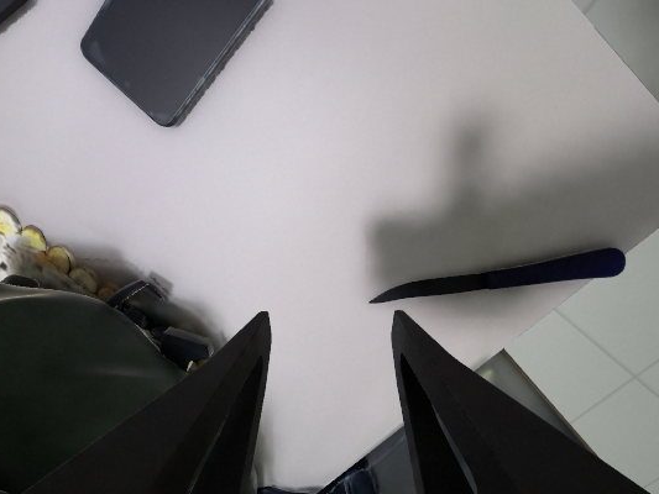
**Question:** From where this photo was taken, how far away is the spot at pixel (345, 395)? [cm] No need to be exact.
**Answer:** 31 centimeters

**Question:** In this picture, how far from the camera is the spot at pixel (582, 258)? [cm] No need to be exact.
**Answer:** 24 centimeters

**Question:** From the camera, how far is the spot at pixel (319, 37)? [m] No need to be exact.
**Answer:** 0.21 meters

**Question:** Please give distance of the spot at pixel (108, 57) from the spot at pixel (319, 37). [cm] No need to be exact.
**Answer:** 15 centimeters

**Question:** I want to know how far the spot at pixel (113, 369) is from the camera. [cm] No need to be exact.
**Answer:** 21 centimeters

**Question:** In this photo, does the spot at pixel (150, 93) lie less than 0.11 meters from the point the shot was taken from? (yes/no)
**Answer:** no

